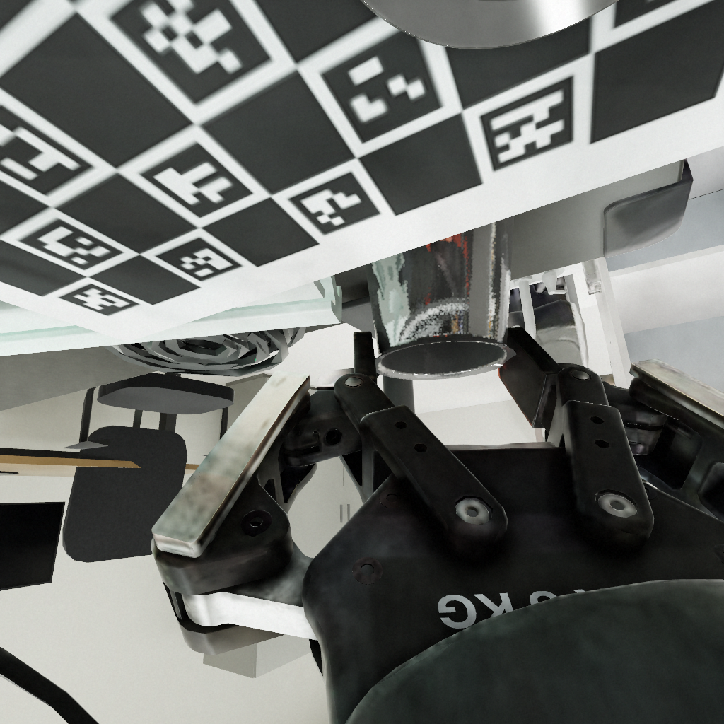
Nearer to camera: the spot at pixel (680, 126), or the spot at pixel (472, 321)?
spot at pixel (680, 126)
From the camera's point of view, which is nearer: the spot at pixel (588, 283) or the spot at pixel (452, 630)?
spot at pixel (452, 630)
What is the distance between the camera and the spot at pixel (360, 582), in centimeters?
6.9
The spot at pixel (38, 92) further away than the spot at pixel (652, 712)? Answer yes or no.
Yes
